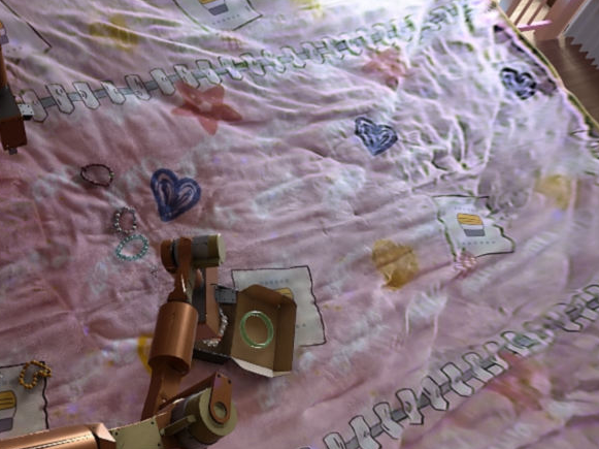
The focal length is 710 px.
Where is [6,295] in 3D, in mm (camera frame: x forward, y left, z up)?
(1350, 559, -136)

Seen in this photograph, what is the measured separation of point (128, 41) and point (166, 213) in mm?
487

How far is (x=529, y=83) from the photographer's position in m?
2.14

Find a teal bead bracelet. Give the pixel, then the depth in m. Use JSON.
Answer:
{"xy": [131, 258], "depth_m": 1.467}

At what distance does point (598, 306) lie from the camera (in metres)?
1.75

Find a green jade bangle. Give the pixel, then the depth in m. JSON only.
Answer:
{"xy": [271, 334], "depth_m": 1.446}

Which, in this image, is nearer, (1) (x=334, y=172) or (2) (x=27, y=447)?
(2) (x=27, y=447)

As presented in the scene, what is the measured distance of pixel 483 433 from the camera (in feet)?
4.88

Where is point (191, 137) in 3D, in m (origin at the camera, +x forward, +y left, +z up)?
(1.663, 0.254, 0.203)

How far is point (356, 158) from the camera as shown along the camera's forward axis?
1798mm

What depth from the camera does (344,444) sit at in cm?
137.9

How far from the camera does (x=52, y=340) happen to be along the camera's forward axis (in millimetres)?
1332

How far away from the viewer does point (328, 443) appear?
4.506ft

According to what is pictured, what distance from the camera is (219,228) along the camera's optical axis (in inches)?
61.58

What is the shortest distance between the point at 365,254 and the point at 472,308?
27.6 cm

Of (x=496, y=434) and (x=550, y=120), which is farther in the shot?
(x=550, y=120)

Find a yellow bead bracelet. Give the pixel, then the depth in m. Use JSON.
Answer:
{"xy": [41, 372], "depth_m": 1.285}

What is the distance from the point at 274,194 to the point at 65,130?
490 mm

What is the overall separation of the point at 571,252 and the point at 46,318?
1.27 meters

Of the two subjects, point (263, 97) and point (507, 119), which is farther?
point (507, 119)
